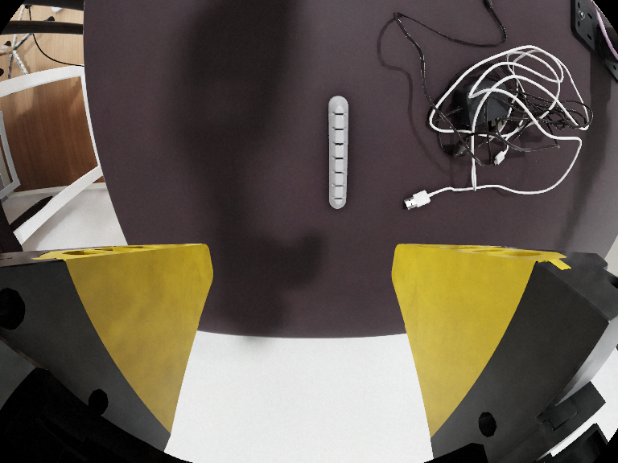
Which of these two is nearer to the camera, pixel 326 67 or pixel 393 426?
pixel 326 67

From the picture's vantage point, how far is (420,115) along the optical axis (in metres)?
0.23

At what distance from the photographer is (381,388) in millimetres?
367

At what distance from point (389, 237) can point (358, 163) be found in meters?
0.11

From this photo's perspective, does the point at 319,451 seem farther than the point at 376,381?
No

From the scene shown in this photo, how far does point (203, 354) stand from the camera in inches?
15.77

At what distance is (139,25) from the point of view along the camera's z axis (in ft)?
0.52

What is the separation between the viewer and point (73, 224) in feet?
2.30

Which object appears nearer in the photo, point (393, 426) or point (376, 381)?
point (393, 426)

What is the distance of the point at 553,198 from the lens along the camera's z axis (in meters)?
0.28

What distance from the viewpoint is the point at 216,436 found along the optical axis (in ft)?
0.92

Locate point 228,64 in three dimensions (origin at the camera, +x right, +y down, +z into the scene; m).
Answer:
(-0.078, -0.162, 0.199)

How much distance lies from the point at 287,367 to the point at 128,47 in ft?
1.70

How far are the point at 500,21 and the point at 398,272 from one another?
0.32m

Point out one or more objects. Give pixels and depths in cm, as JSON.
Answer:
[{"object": "black electronic accessory", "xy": [463, 111], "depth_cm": 20.8}, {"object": "white cable", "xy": [418, 202], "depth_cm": 27.5}, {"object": "black cable", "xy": [557, 122], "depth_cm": 16.2}]

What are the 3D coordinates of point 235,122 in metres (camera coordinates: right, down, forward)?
(-0.075, -0.111, 0.234)

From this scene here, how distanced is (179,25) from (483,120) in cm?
32.6

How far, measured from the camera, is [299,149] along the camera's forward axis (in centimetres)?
25.3
